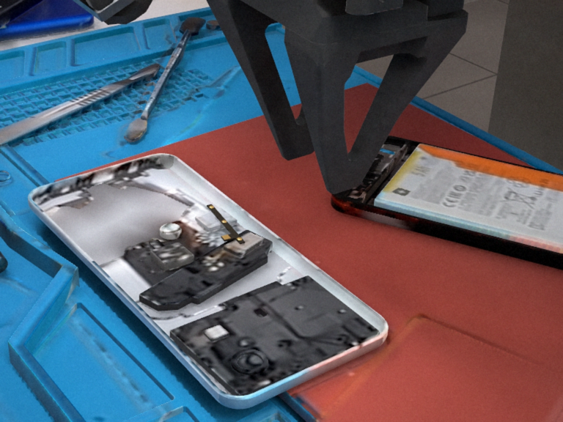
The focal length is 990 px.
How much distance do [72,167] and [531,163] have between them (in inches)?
9.18

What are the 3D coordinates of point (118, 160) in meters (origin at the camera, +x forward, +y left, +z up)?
(0.499, 0.082, 0.026)

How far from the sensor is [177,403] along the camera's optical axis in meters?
0.345

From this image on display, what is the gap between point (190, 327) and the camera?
364 millimetres

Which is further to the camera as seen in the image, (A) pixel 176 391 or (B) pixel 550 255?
(B) pixel 550 255

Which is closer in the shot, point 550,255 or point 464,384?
point 464,384

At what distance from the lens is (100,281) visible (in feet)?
1.343

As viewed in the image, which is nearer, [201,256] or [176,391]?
[176,391]

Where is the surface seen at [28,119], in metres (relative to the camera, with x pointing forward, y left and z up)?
(0.525, 0.134, 0.048)

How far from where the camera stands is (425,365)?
0.359 m

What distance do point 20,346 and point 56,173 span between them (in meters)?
0.146

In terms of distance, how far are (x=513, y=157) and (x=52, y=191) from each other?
0.745 ft

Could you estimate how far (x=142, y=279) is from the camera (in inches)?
15.55

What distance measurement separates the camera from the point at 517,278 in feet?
1.342

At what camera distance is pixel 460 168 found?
18.41 inches

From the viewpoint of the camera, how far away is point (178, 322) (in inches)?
14.65

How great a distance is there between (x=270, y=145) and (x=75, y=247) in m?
0.134
